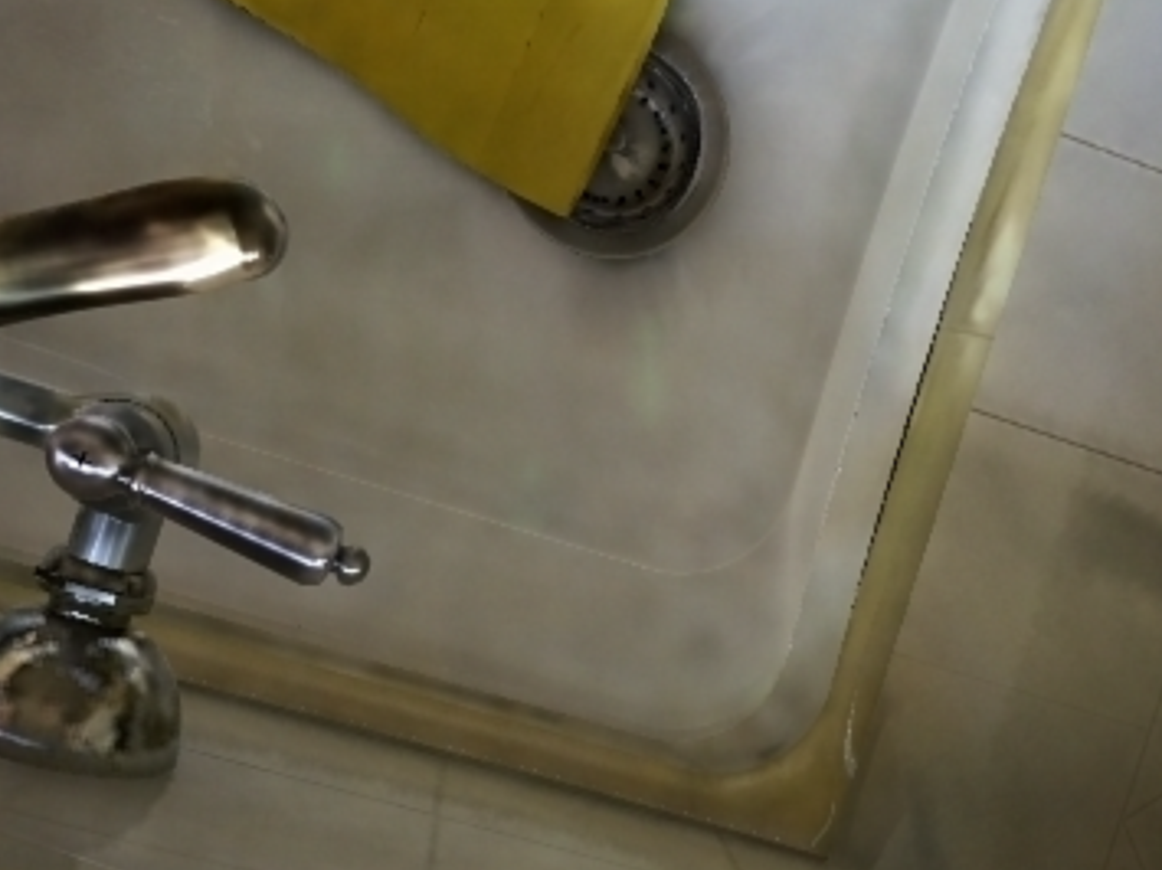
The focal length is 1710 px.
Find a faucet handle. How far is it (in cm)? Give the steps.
Location: (299, 538)
Opposite edges: (49, 439), (365, 578)
Apparent size = √((365 - 49)² + (578 - 439)²) = 345 px
Actual size ≈ 8.5 cm
Depth = focal length · actual size / apparent size = 1710 · 8.5 / 345 = 42.1 cm
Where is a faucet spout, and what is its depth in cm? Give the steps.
Location: (63, 246)
Opposite edges: (109, 193), (129, 303)
Apparent size = √((129 - 109)² + (303 - 193)²) = 112 px
Actual size ≈ 2.7 cm
Depth = focal length · actual size / apparent size = 1710 · 2.7 / 112 = 41.2 cm
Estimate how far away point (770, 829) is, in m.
0.671
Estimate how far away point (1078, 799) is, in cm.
69.0
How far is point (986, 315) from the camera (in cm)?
66.6
